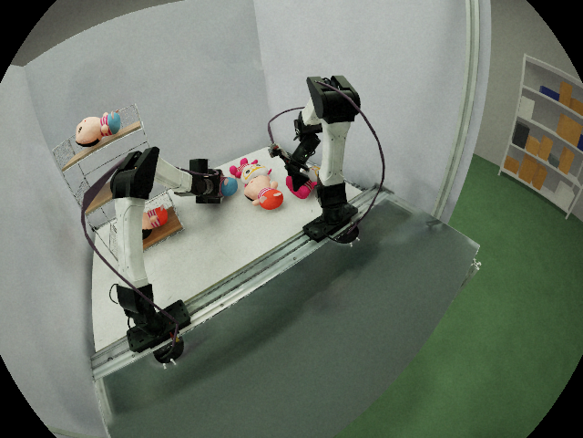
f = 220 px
> What's the depth of the boy stuffed toy at 91,126 in this frame? Reply in plain English.
Roughly 43.5 cm.
> Is the gap between the camera and point 240,293 smaller than 37 cm? (yes/no)
No
> What's the length of the vector from point 349,264 to point 240,293? Reply in plain English.
Around 30.6 cm, point to point.
> which one closer to camera, point 338,272 or point 296,421? Reply in plain English.
Point 296,421 sits closer.
> How distant is point 291,218 from the boy stuffed toy at 91,126? Reply in plain English.
Just about 74.7 cm.
